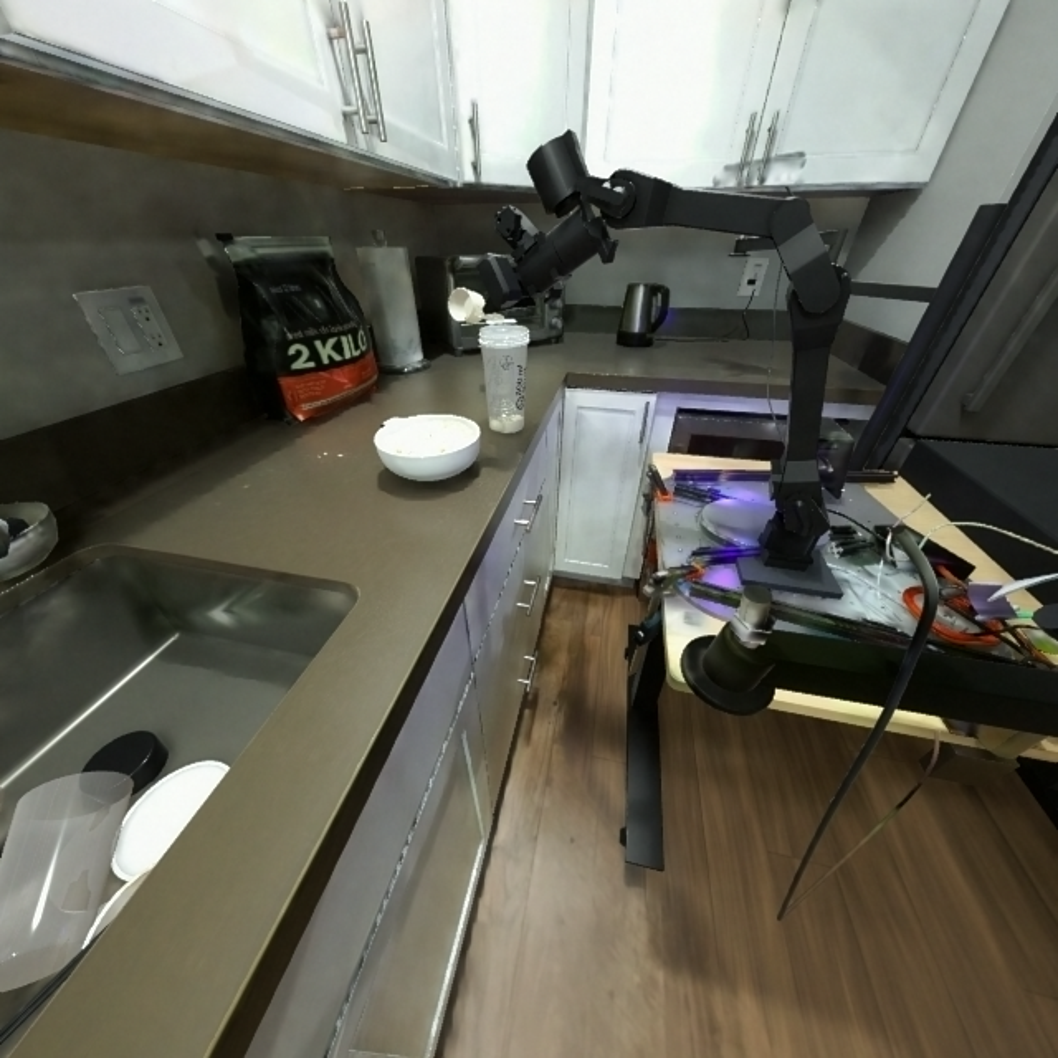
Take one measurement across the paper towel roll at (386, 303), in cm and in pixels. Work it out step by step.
Actual size ≈ 12.8 cm
Opposite edges: (368, 308), (414, 298)
Size in pixels = sqrt((414 - 368)^2 + (308 - 298)^2) = 47 px
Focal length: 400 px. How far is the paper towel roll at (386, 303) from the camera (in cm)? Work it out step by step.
Depth = focal length * actual size / size in pixels = 400 * 12.8 / 47 = 108.9 cm
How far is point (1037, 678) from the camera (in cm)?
18.1
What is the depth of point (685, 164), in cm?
110.4
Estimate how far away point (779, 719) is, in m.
1.275
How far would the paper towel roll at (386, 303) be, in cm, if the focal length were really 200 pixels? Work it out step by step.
Depth = focal length * actual size / size in pixels = 200 * 12.8 / 47 = 54.5 cm
